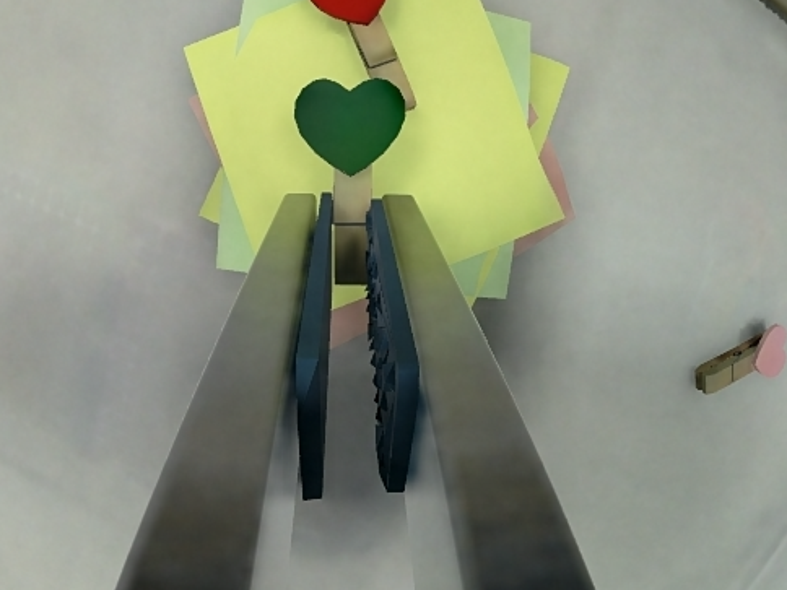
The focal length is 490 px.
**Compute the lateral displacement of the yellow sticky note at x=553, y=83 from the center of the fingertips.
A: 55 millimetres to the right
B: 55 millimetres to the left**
A

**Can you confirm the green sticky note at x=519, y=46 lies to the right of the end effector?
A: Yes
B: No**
A

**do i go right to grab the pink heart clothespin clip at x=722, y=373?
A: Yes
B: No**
A

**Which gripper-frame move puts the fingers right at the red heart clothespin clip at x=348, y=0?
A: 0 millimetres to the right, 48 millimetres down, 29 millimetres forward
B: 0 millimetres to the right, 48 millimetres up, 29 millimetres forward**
B

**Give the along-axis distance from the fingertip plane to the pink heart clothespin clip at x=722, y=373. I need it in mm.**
11 millimetres

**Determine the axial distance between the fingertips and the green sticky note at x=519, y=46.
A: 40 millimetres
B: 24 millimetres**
A

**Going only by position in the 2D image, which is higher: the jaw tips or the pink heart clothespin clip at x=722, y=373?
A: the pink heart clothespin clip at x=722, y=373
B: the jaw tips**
B

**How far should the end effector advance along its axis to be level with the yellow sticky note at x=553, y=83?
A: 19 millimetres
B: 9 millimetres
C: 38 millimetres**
C

